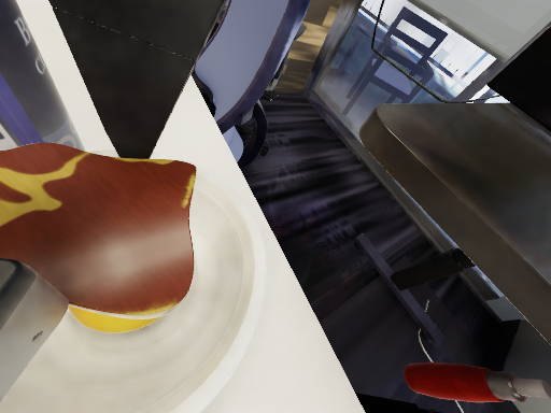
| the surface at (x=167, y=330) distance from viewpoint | 14 cm |
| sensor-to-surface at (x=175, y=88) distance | 7 cm |
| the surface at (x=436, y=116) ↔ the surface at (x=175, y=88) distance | 17 cm |
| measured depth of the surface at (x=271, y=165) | 140 cm |
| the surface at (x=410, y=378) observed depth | 20 cm |
